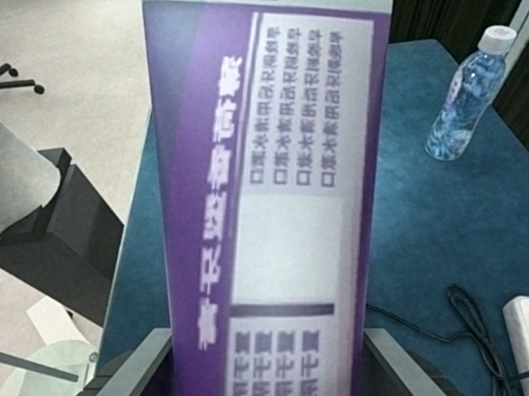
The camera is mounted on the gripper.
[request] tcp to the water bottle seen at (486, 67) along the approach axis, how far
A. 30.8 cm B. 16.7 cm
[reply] A
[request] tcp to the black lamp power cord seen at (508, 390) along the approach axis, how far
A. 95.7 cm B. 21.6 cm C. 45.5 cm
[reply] B
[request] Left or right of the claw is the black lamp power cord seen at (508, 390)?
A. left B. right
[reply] B
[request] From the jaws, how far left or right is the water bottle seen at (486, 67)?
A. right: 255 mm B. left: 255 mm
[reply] A
